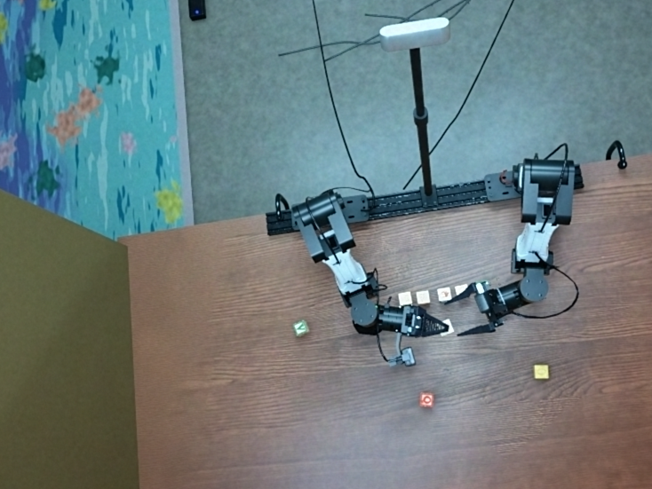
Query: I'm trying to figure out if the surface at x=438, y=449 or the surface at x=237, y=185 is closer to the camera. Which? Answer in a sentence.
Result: Looking at the surface at x=438, y=449 and the surface at x=237, y=185, what sits nearer the lens is the surface at x=438, y=449.
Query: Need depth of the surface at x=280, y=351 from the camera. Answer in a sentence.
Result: Along the camera's viewing axis, the surface at x=280, y=351 is 1.74 m out.
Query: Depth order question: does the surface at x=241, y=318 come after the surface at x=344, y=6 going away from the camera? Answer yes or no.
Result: No
